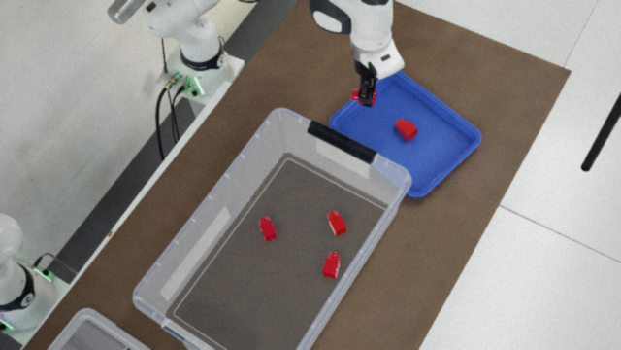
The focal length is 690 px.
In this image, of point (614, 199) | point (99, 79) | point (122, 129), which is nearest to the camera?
point (614, 199)

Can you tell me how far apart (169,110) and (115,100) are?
0.367m

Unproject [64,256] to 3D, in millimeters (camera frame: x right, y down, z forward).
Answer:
(-917, 302, 2570)

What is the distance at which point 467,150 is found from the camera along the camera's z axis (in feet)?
5.761

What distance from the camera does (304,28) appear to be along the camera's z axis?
2.029m

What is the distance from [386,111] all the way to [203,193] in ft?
1.763

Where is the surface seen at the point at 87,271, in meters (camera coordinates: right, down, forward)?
(-0.553, 0.240, 1.714)

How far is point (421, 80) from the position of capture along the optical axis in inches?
75.30

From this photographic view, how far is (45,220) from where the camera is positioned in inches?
95.43

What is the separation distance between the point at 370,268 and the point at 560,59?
0.819m

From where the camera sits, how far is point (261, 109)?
6.245 feet

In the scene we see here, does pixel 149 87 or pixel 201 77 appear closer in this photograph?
pixel 201 77

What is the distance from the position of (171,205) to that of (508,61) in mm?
1006

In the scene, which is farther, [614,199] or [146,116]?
[146,116]

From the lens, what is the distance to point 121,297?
1.675m

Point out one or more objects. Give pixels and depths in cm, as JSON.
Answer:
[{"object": "clear plastic box", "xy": [248, 295], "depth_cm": 164.6}, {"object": "red block", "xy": [270, 230], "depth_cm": 168.6}]

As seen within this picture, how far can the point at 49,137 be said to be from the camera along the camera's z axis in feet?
7.404

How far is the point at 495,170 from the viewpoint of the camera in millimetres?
1760
